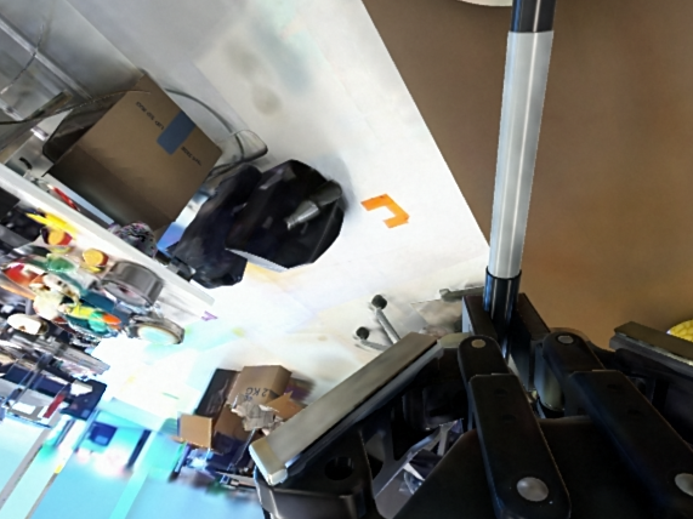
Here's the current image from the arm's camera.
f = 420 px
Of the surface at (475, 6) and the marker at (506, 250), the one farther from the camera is the surface at (475, 6).
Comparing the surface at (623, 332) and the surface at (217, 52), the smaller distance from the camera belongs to the surface at (623, 332).
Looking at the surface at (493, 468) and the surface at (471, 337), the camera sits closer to the surface at (493, 468).
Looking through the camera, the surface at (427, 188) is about 1373 mm away.
